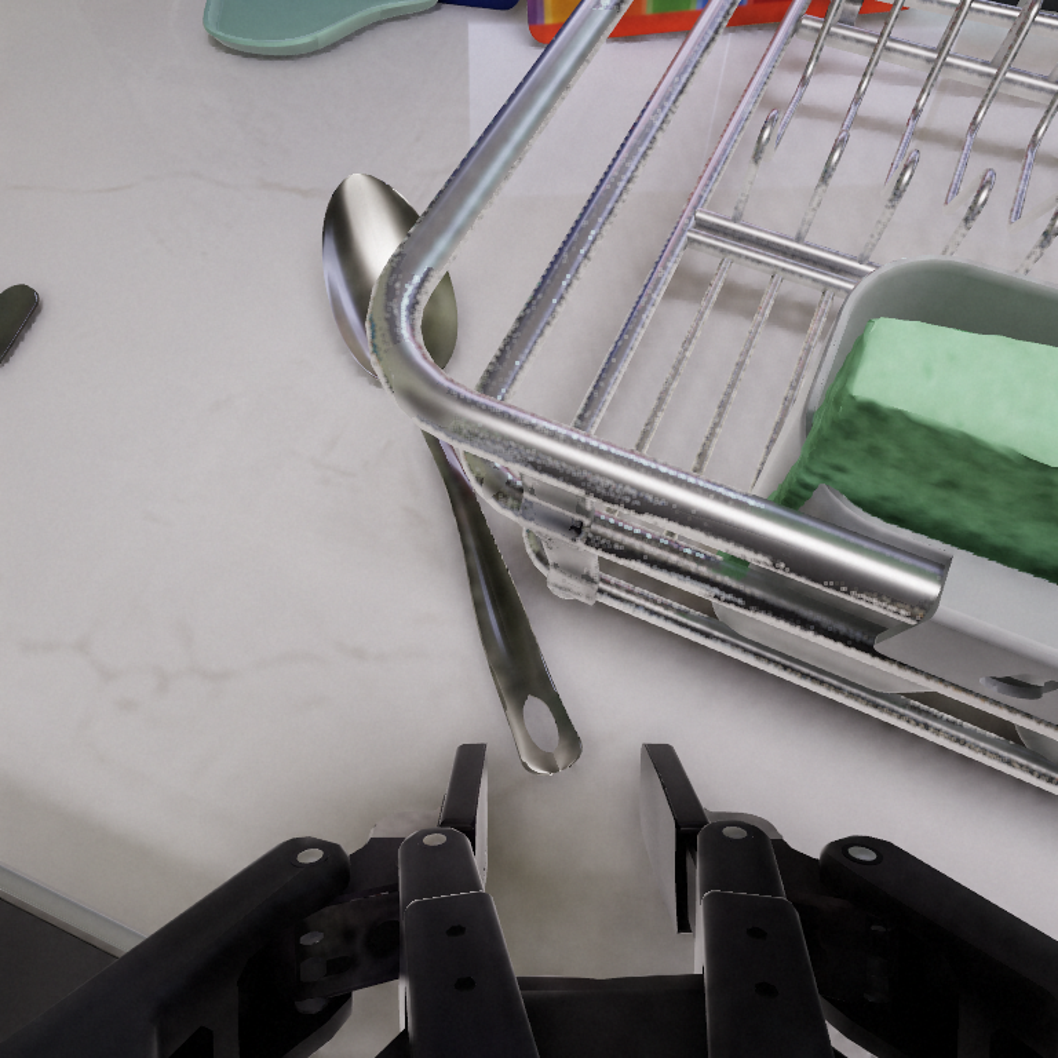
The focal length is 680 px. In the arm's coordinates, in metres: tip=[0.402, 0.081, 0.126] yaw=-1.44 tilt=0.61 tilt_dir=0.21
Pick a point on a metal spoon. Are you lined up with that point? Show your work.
Metal spoon: pixel (525, 660)
Where the gripper would land if lowered vertically: (570, 814)
Gap right in the picture ≈ -0.012 m
Gap up in the picture ≈ 0.043 m
Picture right, in the arm's axes = (cos(yaw), sin(yaw)) = (cos(-1.44), sin(-1.44)) = (0.130, -0.991)
Picture up, in the arm's axes = (-sin(yaw), cos(yaw)) = (0.991, 0.130)
Move = gap right × picture right + gap up × picture up = -0.012 × (0.130, -0.991) + 0.043 × (0.991, 0.130) = (0.041, 0.017) m
Target = tip + move = (0.402, 0.081) + (0.041, 0.017) = (0.443, 0.098) m
Length of the move = √(0.041² + 0.017²) = 0.044 m
Lined up (within 0.02 m)? 0.044 ≥ 0.02, so no
